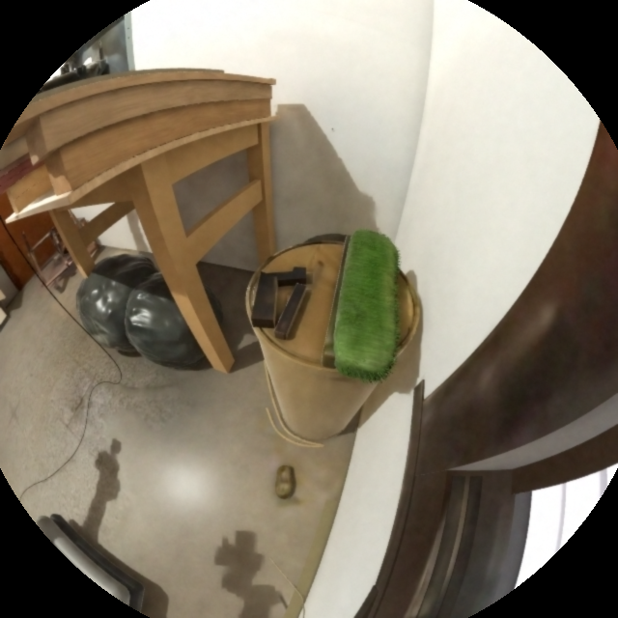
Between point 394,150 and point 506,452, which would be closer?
point 506,452

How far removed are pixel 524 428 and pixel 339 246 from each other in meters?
0.44

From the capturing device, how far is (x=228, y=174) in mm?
898

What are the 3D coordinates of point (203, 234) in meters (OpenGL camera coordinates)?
(-0.285, 0.202, -0.582)

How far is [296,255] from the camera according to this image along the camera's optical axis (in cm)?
45.0

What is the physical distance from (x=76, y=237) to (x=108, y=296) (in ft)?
1.01

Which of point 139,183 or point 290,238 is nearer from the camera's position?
point 139,183

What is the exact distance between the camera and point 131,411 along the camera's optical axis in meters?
0.73

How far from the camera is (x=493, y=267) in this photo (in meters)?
0.17

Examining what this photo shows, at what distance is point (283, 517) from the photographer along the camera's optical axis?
0.55m

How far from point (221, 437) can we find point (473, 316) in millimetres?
830

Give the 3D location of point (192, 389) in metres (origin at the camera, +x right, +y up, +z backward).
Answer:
(-0.459, -0.318, -0.833)

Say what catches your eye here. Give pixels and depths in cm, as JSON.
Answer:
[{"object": "round bucket", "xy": [312, 400], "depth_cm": 41.1}, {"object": "dark bar", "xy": [297, 292], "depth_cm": 36.1}, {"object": "dark brown block", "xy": [264, 315], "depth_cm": 32.5}]

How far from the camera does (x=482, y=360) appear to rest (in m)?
0.17

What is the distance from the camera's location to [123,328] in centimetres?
74.5

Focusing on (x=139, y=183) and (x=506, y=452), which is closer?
(x=506, y=452)

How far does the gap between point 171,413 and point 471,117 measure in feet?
3.79

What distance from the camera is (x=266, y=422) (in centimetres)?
77.0
